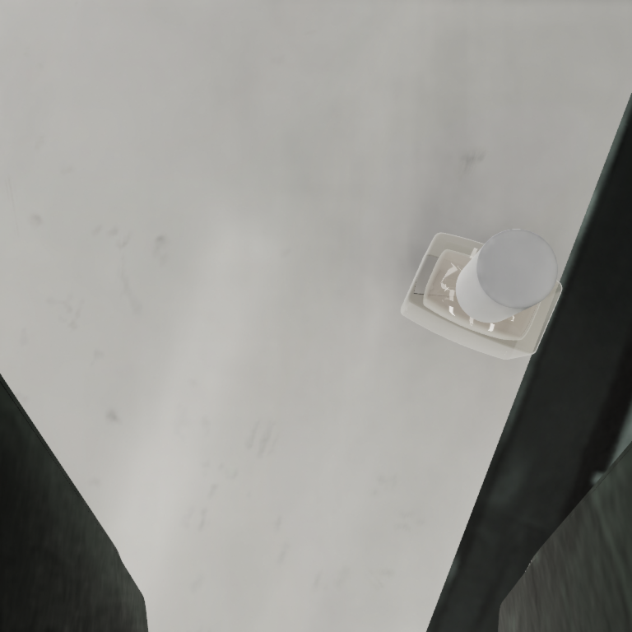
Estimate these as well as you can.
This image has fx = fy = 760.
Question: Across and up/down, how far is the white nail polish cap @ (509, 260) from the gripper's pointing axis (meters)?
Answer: 0.036 meters to the right / 0.037 meters up

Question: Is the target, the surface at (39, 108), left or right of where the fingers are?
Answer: Left

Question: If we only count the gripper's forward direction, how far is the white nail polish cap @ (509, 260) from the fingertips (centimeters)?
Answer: 5.3 centimeters

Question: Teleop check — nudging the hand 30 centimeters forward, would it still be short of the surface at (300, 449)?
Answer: No

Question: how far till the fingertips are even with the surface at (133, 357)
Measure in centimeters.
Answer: 12.2 centimeters

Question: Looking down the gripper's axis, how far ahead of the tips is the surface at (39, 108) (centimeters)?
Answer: 13.4 centimeters

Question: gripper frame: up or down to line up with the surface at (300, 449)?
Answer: Down

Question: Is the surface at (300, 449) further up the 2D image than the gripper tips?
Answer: Yes

